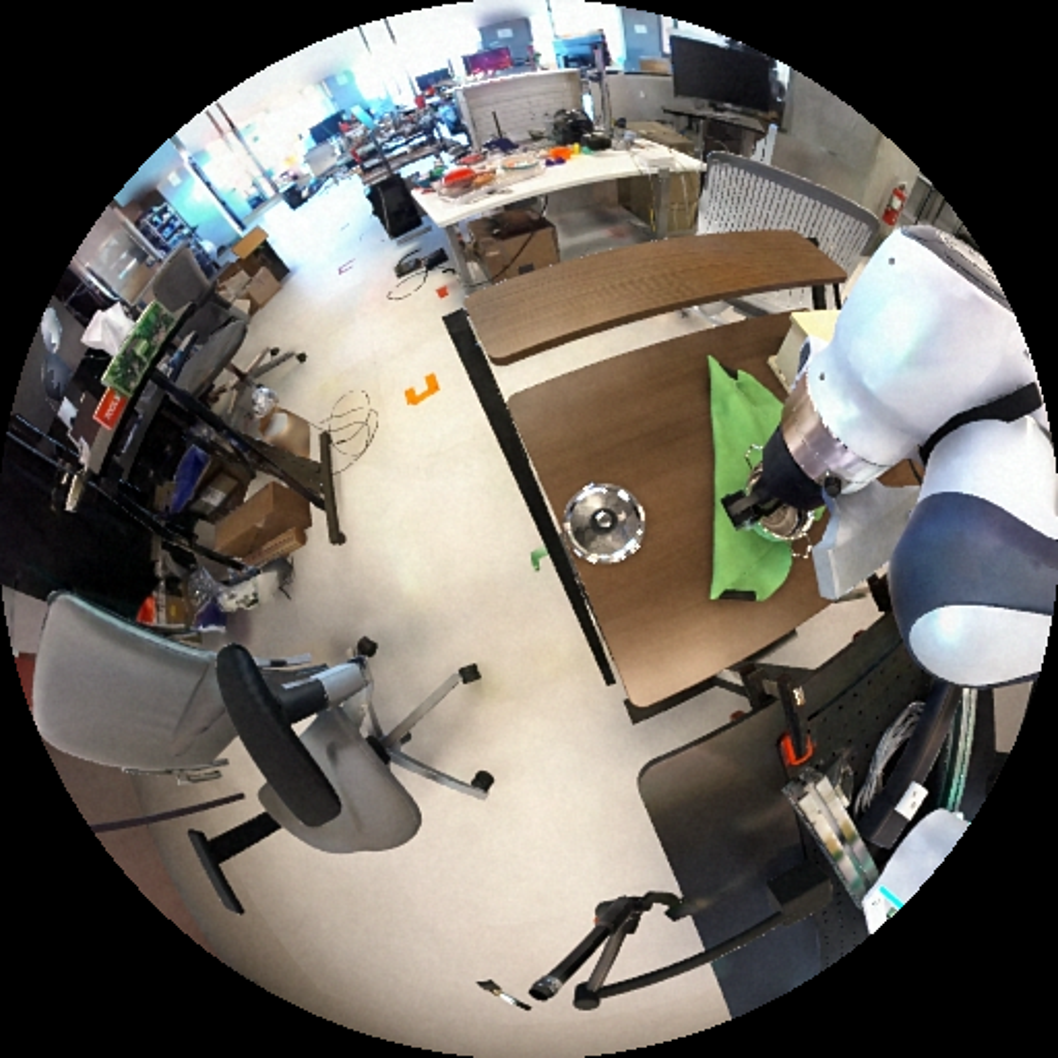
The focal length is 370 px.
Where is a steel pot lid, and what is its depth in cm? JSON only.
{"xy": [596, 509], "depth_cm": 43.3}
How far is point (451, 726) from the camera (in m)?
1.051
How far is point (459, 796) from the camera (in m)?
0.978
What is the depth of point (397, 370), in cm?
148.3
